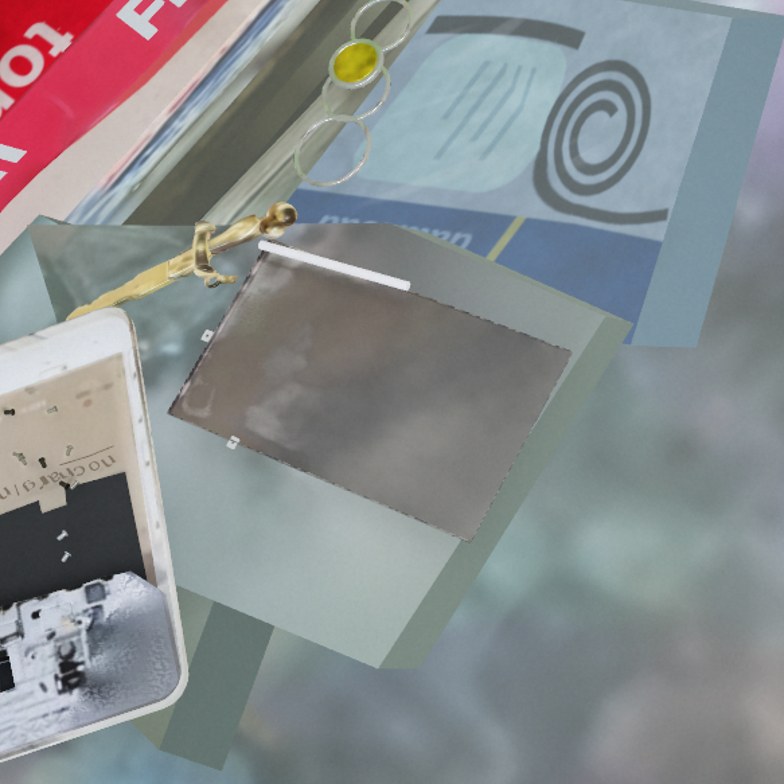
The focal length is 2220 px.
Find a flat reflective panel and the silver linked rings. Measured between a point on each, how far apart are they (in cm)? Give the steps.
Flat reflective panel: pixel (354, 375), depth ≈ 76.7 cm
Silver linked rings: pixel (353, 65), depth ≈ 82.0 cm
Gap across the image ≈ 11.4 cm
Depth gap = 82.0 - 76.7 = 5.3 cm
Straight-line distance = sqrt(gap across the image^2 + depth gap^2) = sqrt(11.4^2 + 5.3^2) = 12.6 cm
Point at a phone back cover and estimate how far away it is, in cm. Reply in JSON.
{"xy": [74, 371], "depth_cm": 79.9}
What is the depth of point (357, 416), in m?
0.76
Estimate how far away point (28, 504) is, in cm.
78.1
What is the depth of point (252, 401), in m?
0.77
